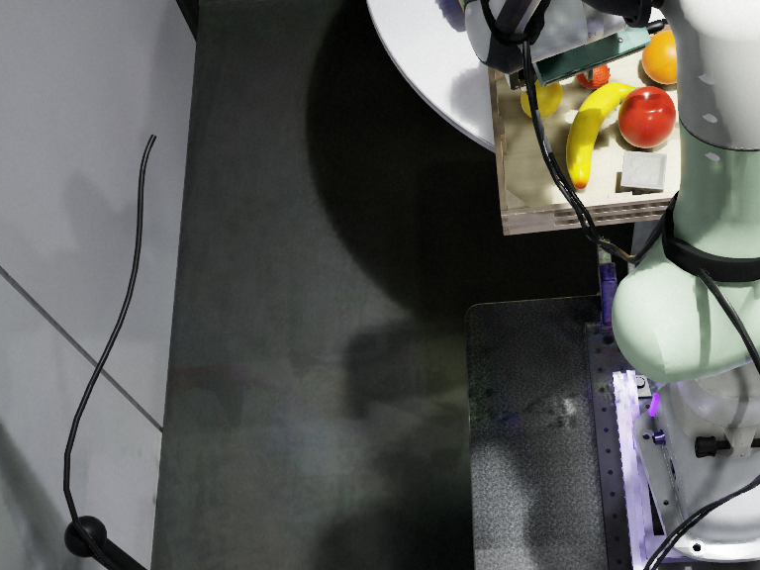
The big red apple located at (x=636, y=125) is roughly 0.08 meters across.
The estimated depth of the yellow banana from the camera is 1.46 meters.
